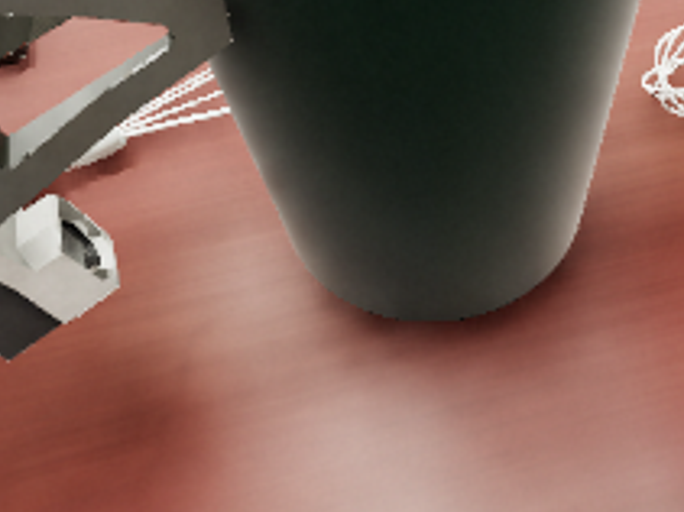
<question>At what distance from the camera does the white whisk at pixel <105, 150> appear?</question>
<answer>16.6 in</answer>
<question>What is the distance between the camera and the surface at <335, 30>?</question>
<answer>7.5 in</answer>
<question>Is distance camera to the surface at <432, 264> smaller than 7 in? Yes or no?</question>
<answer>no</answer>
<question>Do you think the surface at <669, 367> or the surface at <436, 43> is closer to the camera?</question>
<answer>the surface at <436, 43></answer>
<question>What's the distance to the surface at <445, 400> from the camera position?</question>
<answer>12.9 in</answer>
<question>Estimate the extra distance from the camera to the surface at <163, 358> compared with the surface at <442, 98>.</question>
<answer>6.2 in</answer>
